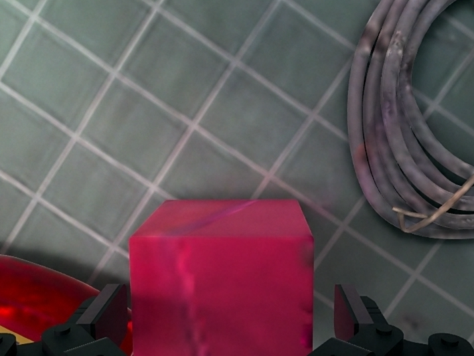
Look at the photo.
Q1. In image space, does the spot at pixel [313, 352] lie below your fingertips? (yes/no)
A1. Yes.

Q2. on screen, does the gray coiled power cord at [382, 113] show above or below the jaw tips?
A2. The gray coiled power cord at [382, 113] appears above the jaw tips in the picture.

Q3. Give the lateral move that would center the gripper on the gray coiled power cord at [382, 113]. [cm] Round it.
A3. 7 centimetres right to line up with the gray coiled power cord at [382, 113].

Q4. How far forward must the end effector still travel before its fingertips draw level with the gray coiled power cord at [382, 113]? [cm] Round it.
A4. Approximately 4 centimetres.

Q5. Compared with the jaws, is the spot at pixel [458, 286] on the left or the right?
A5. My answer: right.

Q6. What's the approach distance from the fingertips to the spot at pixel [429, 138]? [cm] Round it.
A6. The spot at pixel [429, 138] is 4 centimetres ahead.

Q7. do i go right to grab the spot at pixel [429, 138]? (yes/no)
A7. Yes.

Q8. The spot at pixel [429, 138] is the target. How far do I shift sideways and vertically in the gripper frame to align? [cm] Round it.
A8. To center the spot at pixel [429, 138] on the tool axis, the gripper moves 10 centimetres right and 7 centimetres up.

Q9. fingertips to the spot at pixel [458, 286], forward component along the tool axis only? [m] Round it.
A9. About 0.05 metres.

